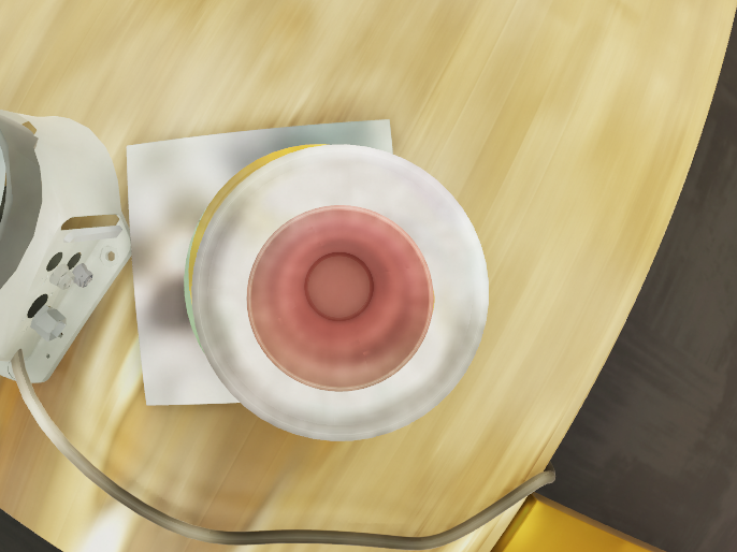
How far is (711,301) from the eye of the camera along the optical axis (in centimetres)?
120.5

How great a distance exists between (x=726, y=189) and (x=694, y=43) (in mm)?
992

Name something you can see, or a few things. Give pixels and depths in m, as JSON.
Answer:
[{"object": "cup", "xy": [356, 287], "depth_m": 0.379}]

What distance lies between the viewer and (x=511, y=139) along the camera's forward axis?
1.362ft

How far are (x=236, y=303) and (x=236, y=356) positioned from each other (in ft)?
0.115

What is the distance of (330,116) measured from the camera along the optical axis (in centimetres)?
40.6

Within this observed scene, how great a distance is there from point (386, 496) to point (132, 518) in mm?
217

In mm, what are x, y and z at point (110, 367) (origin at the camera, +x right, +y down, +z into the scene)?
(-206, 74, 402)

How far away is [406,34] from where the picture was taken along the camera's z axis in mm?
408

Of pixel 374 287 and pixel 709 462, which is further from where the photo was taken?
pixel 709 462

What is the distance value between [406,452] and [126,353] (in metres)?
0.236

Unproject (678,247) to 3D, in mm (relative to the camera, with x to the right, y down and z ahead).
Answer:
(757, -68, 1195)

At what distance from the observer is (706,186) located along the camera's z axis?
1.196 metres

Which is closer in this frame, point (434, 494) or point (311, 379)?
point (311, 379)

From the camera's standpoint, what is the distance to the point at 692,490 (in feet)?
4.003

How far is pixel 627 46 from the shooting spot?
41.9 cm

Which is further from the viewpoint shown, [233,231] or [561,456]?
[561,456]

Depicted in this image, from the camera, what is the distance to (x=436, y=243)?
345 millimetres
